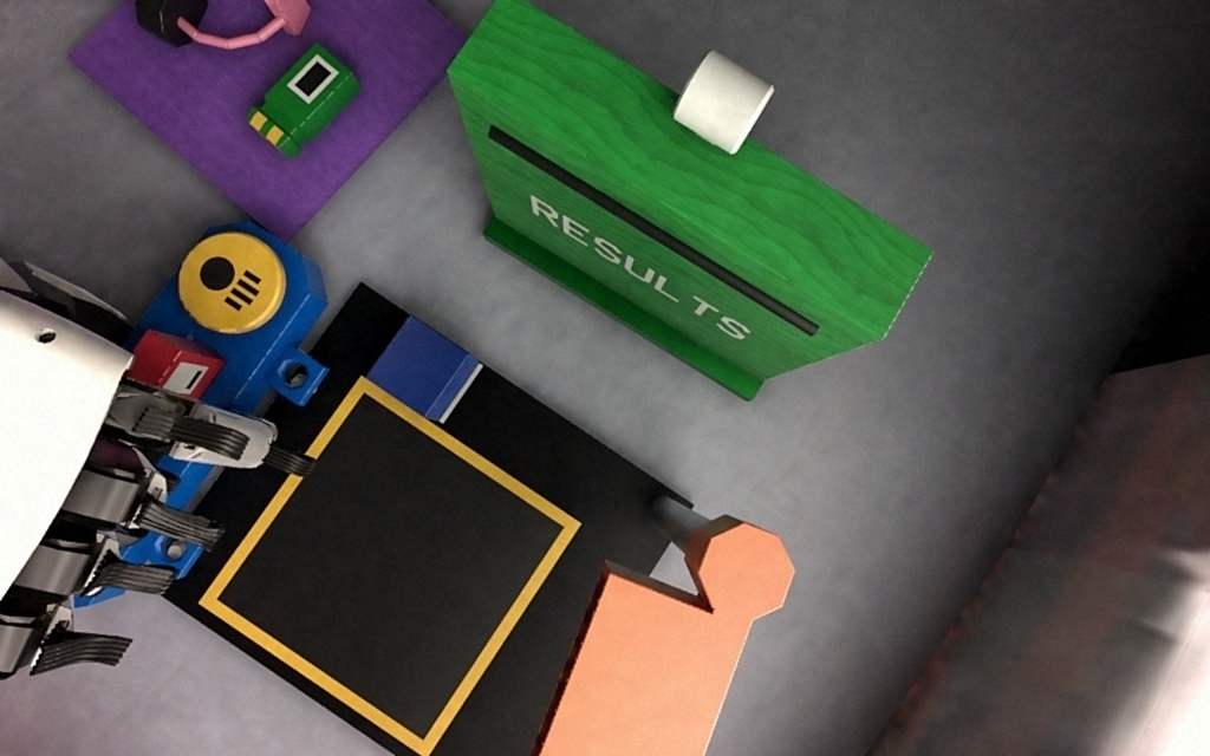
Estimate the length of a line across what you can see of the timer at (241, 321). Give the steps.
Physical span ≈ 6.8 cm
Edges: (173, 275), (324, 376)
Apparent span = √((324 - 173)² + (376 - 275)²) = 182 px
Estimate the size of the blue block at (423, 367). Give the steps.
Physical span ≈ 3.0 cm
Edges: (400, 402), (445, 336)
Apparent span = √((445 - 400)² + (402 - 336)²) = 80 px
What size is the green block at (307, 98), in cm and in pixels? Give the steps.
Physical span ≈ 4.5 cm
Edges: (267, 140), (341, 63)
Apparent span = √((341 - 267)² + (140 - 63)²) = 107 px
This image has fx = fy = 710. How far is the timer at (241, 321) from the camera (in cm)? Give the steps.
Distance = focal length × physical span / apparent span = 710 × 6.8 / 182 = 26.5 cm
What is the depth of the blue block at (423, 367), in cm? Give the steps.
Distance = focal length × physical span / apparent span = 710 × 3.0 / 80 = 26.6 cm
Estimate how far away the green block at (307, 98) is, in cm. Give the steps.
Distance = focal length × physical span / apparent span = 710 × 4.5 / 107 = 29.9 cm
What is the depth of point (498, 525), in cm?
29.6
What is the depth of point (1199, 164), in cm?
33.2
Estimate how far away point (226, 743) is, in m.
0.29
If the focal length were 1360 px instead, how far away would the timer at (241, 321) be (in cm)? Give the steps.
Distance = focal length × physical span / apparent span = 1360 × 6.8 / 182 = 50.8 cm
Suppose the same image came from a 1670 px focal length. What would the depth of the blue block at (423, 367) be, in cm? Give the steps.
Distance = focal length × physical span / apparent span = 1670 × 3.0 / 80 = 62.6 cm
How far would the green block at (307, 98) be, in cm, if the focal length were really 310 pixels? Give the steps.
Distance = focal length × physical span / apparent span = 310 × 4.5 / 107 = 13.0 cm
